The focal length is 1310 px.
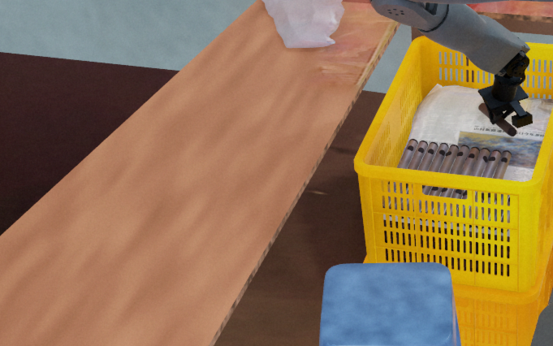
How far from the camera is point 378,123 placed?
2999 millimetres

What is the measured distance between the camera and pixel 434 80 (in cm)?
336.4

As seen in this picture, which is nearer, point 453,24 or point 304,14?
point 453,24

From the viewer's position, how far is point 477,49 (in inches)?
115.09

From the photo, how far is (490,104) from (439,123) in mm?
182

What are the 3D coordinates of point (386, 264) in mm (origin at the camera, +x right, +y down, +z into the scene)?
(238, 197, 2830)

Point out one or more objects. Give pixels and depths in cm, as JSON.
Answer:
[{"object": "yellow crate", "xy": [542, 205], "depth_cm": 295.9}]

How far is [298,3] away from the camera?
3.32 m

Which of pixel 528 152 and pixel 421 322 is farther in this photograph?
pixel 528 152

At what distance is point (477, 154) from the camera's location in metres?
3.12

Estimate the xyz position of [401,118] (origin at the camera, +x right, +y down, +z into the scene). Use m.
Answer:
(0.304, -0.131, 3.190)

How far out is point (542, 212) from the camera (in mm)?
2969

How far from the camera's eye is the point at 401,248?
9.735ft

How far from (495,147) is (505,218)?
372mm

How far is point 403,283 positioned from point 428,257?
0.707ft

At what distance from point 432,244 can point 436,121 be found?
45.4 cm

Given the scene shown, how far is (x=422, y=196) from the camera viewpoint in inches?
112.90

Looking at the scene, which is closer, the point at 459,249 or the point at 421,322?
the point at 421,322
